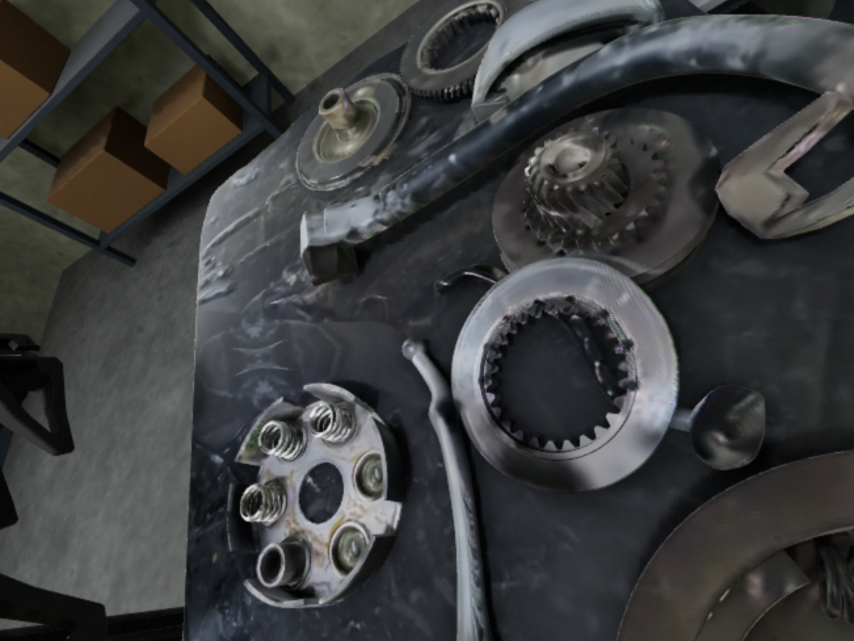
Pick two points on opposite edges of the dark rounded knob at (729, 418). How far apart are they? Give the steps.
Real size ≈ 3.1 cm
Edge pixels: (696, 453), (755, 391)
Apparent size = sqrt((755 - 696)^2 + (453 - 391)^2) = 86 px
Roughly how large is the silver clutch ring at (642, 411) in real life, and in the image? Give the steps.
Real size ≈ 9.4 cm
Edge pixels: (484, 294), (649, 458)
Apparent size = sqrt((649 - 484)^2 + (458 - 294)^2) = 233 px
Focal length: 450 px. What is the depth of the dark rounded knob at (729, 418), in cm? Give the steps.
Distance from the camera = focal length * real size / apparent size = 450 * 3.1 / 86 = 16.2 cm
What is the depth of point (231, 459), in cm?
29.2
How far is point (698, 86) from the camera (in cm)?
22.6
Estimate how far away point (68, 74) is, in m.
1.580
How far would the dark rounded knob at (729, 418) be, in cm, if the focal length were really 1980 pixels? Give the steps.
Distance from the camera = focal length * real size / apparent size = 1980 * 3.1 / 86 = 71.4 cm
